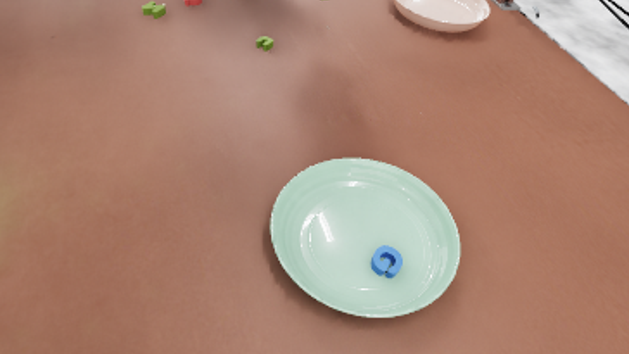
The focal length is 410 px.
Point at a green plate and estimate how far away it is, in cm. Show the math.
Position in the image: (356, 206)
Opposite edges: (271, 238), (459, 238)
Size in the image = 459 - 271 = 188 px
Real size: about 19.9 cm
Distance = focal length * real size / size in the image = 410 * 19.9 / 188 = 43.4 cm
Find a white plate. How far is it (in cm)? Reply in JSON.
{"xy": [465, 6], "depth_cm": 87.6}
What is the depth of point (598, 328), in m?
0.423
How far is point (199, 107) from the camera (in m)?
0.567
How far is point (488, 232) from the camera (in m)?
0.488
